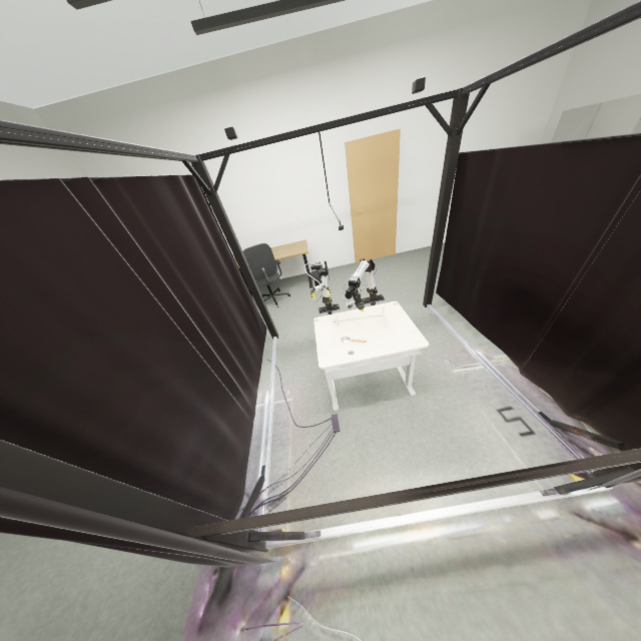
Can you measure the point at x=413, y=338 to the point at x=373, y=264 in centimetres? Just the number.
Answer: 67
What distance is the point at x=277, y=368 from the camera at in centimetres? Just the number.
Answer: 249
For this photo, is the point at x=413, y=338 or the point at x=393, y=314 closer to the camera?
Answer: point at x=413, y=338
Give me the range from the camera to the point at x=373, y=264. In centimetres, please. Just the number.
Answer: 166
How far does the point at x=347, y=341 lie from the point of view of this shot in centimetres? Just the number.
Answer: 157
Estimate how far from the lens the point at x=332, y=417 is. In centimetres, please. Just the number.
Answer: 186
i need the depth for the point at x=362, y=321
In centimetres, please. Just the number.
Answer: 175
